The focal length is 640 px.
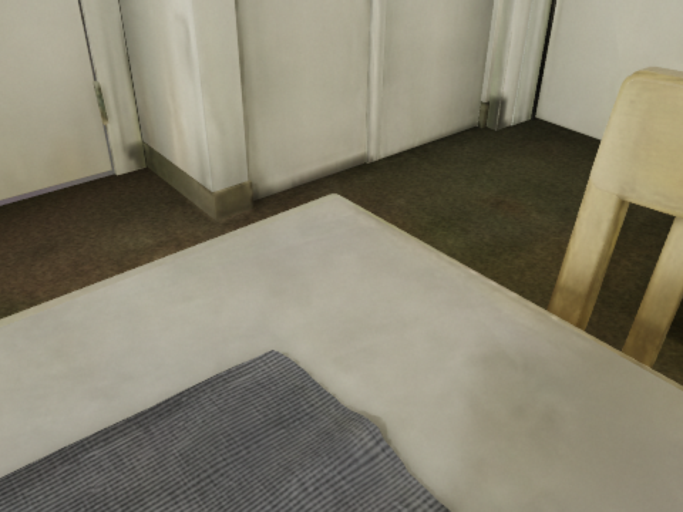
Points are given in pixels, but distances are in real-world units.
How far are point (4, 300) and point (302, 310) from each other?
151.4 cm

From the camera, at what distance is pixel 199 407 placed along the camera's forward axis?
1.239ft

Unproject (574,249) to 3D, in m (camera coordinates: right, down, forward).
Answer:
(0.199, -0.005, 0.549)

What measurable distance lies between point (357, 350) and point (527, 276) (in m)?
1.491

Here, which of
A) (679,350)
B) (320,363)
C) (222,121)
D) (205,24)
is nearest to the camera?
(320,363)

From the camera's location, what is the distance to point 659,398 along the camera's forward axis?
1.287 ft

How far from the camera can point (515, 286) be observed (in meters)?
1.782

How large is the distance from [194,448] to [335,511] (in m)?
0.087

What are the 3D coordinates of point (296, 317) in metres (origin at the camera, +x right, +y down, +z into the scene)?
(-0.032, 0.044, 0.454)

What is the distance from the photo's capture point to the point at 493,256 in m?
1.909

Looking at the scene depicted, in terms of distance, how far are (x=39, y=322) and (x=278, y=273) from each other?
17.4 cm

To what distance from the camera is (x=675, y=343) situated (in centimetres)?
158.8

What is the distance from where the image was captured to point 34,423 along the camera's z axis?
0.370 metres

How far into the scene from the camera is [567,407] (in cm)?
38.5

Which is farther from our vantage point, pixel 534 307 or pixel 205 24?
pixel 205 24

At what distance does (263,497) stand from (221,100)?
171.1 centimetres

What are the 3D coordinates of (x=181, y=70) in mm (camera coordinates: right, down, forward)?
(-476, -552, 1900)

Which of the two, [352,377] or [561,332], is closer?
[352,377]

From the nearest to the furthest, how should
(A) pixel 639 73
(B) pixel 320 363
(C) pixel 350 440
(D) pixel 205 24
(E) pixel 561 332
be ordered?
(C) pixel 350 440 < (B) pixel 320 363 < (E) pixel 561 332 < (A) pixel 639 73 < (D) pixel 205 24

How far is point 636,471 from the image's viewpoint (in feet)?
1.137

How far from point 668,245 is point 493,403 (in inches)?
8.91

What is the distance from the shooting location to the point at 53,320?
0.448 meters

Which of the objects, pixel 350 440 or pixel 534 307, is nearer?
pixel 350 440
